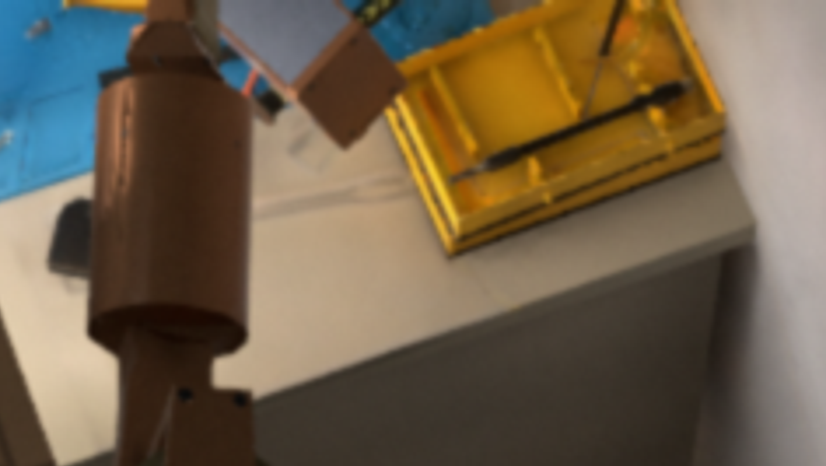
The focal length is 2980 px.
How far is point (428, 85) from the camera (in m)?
1.498
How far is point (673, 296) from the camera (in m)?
1.608
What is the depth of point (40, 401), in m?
1.453
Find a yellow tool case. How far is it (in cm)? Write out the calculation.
Pixel: (526, 85)
Edge pixels: (416, 157), (694, 42)
Size in pixels = sqrt((694 - 416)**2 + (157 - 42)**2) = 301 px
True size ~ 15.8 cm
Depth = focal length * true size / size in pixels = 2980 * 15.8 / 301 = 156.4 cm
